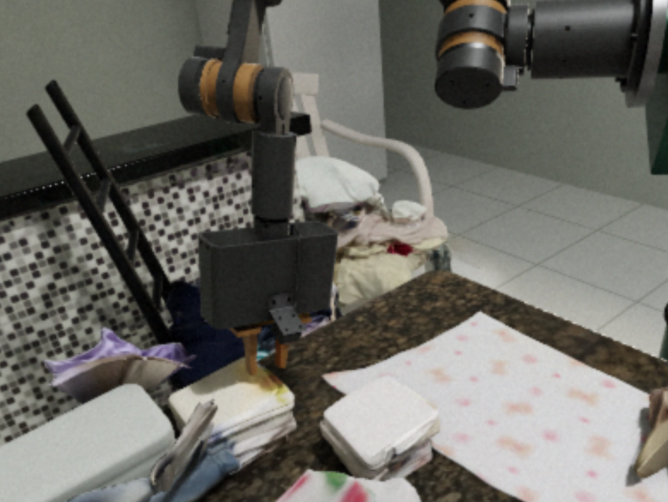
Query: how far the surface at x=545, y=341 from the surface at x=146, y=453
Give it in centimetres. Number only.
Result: 52.8
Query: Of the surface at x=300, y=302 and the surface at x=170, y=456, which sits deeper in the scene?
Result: surface at x=300, y=302
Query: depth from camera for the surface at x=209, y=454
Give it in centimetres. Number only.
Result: 61.9
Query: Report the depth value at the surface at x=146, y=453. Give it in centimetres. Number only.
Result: 57.4
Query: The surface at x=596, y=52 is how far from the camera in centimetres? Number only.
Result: 75.5
